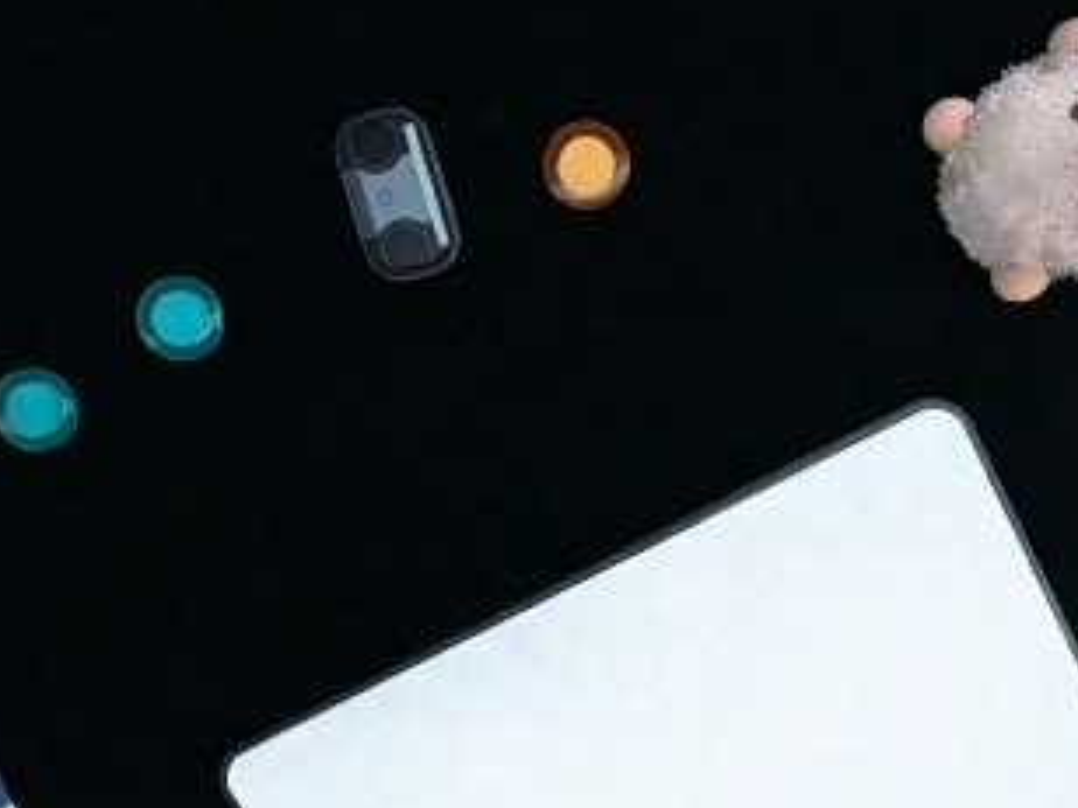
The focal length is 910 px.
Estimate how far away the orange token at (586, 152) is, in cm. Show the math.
Actual size ≈ 2.8 cm
Edges: (586, 122), (586, 209)
Size in the image = 209 - 122 = 87 px
Depth = focal length · actual size / size in the image = 910 · 2.8 / 87 = 29.3 cm
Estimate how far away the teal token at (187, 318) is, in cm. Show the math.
Actual size ≈ 2.9 cm
Edges: (137, 318), (223, 318)
Size in the image = 223 - 137 = 86 px
Depth = focal length · actual size / size in the image = 910 · 2.9 / 86 = 30.7 cm
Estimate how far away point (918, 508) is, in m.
0.32
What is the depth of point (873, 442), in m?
0.32
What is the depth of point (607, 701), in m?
0.33
